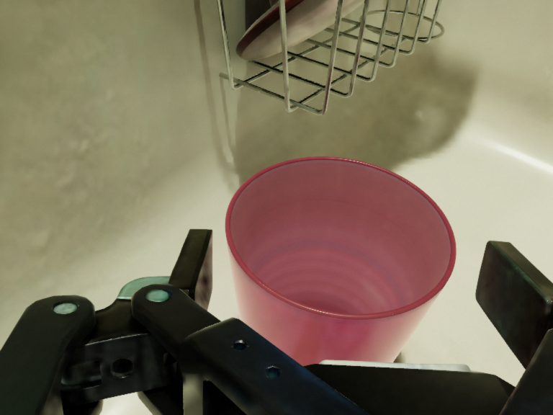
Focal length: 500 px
<question>which one closer to camera, the spot at pixel (42, 37) or the spot at pixel (284, 261)?</question>
<answer>the spot at pixel (42, 37)</answer>
<question>What's the camera's distance to the spot at pixel (379, 377)?</question>
<answer>roughly 93 mm</answer>
<question>what's the real distance the wire sink caddy @ (340, 6) to the spot at pixel (379, 377)</question>
<answer>roughly 139 mm</answer>
<question>I want to know how far the spot at pixel (6, 324) is from the spot at pixel (499, 19).</question>
<answer>roughly 338 mm</answer>
<question>Looking at this photo, would you say the wire sink caddy @ (340, 6) is nearer to the camera than the spot at pixel (499, 19)?</question>
<answer>yes</answer>
